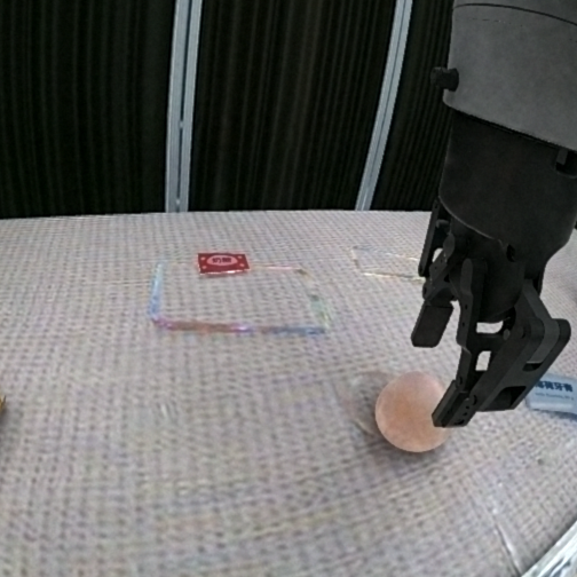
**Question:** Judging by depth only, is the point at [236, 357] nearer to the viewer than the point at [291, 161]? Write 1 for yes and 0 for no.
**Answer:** 1

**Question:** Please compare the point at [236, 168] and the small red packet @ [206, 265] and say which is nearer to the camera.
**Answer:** The small red packet @ [206, 265]

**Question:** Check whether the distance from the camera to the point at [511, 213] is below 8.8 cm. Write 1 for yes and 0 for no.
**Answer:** 0

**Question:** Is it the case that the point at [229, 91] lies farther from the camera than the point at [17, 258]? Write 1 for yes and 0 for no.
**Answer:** 1

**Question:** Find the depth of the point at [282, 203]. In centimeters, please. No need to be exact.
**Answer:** 101 cm

